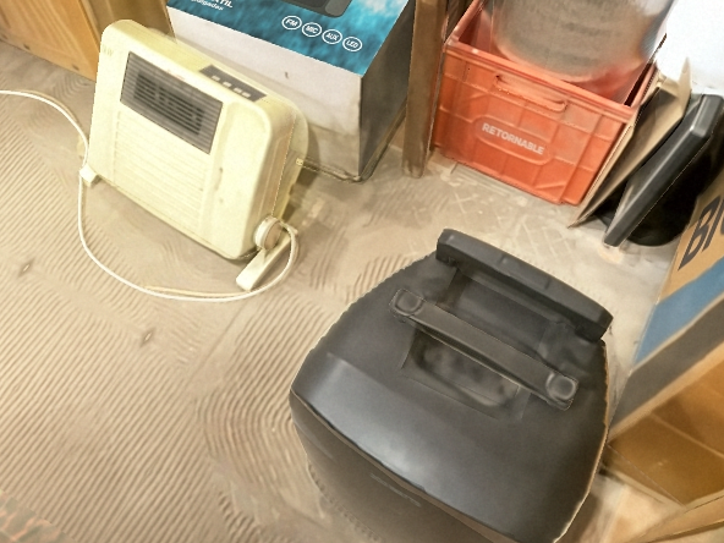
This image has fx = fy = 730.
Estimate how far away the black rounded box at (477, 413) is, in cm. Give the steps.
Actual span ≈ 32.8 cm
Opposite edges: (327, 328), (593, 480)
Apparent span = sqrt((593 - 327)^2 + (480 - 328)^2) = 306 px
Distance = focal length * actual span / apparent span = 730 * 32.8 / 306 = 78.2 cm
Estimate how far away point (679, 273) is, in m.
1.238
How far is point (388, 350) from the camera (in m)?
0.795
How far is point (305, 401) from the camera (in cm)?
81.2
